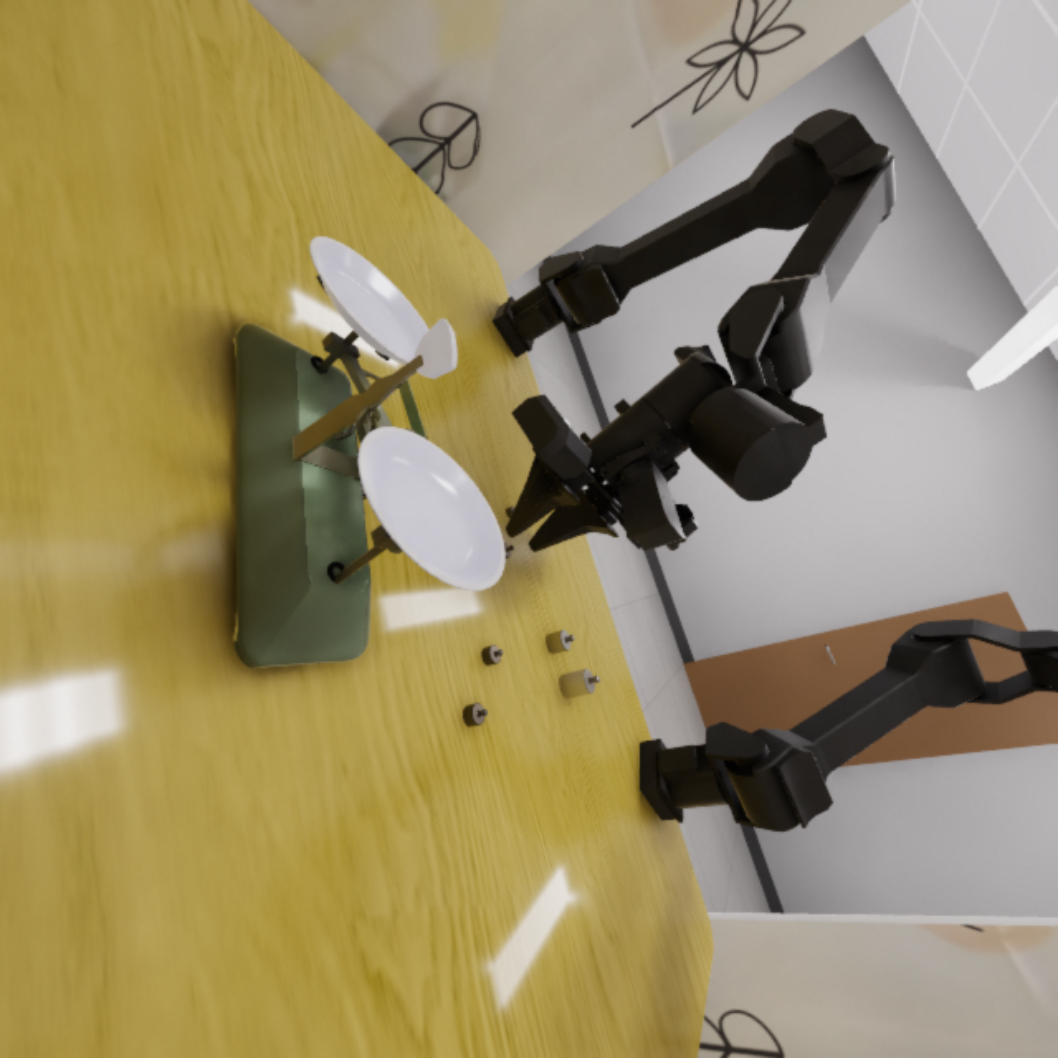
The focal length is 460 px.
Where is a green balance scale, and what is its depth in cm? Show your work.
Location: (306, 465)
Opposite edges: (345, 339), (345, 662)
Size in the image = 662 - 339 = 323 px
Real size ≈ 17.6 cm
Distance from the camera = focal length * real size / size in the image = 460 * 17.6 / 323 = 25.1 cm
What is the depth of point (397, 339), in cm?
26.2
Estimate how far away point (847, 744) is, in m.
0.475
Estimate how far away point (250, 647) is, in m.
0.205
